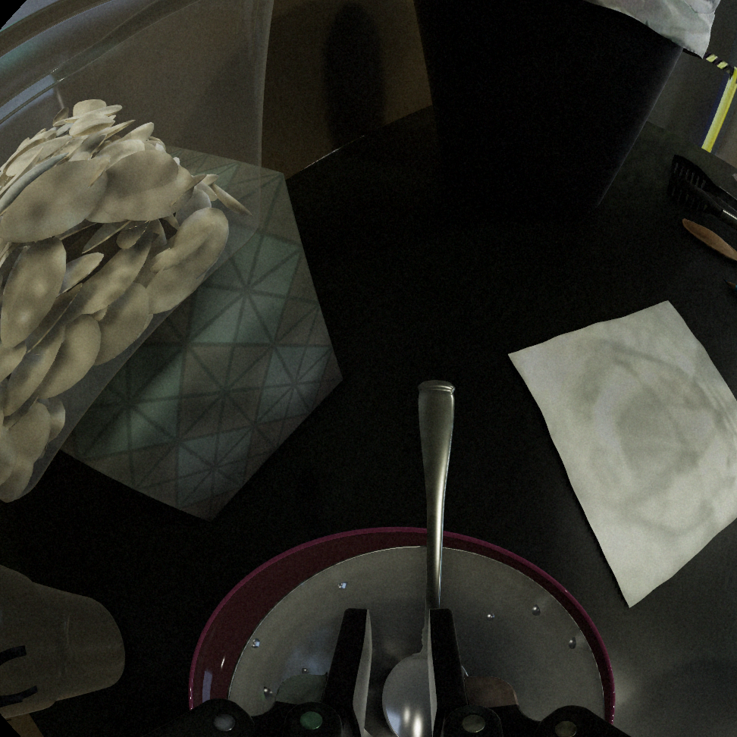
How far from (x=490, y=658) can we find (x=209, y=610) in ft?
0.45

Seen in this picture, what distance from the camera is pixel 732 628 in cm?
9.2

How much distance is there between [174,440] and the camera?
0.420ft

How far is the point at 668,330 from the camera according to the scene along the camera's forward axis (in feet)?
0.67

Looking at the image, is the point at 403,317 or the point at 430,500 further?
the point at 403,317

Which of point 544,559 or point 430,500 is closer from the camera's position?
point 430,500

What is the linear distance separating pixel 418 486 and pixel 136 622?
0.18 m

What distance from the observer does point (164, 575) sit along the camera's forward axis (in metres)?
0.16

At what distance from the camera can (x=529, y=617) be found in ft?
0.36

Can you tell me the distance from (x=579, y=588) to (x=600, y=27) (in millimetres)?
320

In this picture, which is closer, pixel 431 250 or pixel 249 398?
pixel 249 398

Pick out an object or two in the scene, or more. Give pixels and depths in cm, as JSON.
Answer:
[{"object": "wooden spoon", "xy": [705, 237], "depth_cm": 25.4}, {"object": "white napkin", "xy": [697, 451], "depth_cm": 15.5}, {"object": "silver spoon", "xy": [412, 724], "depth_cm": 10.1}]

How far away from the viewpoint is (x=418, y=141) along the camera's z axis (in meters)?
0.39

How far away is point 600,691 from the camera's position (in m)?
0.07

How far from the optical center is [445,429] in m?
0.12

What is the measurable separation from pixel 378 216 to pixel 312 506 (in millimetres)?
239

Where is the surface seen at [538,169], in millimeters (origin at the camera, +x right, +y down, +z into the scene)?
(132, -160, 240)

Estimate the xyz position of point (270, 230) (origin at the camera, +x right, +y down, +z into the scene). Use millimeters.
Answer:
(-34, -46, 116)
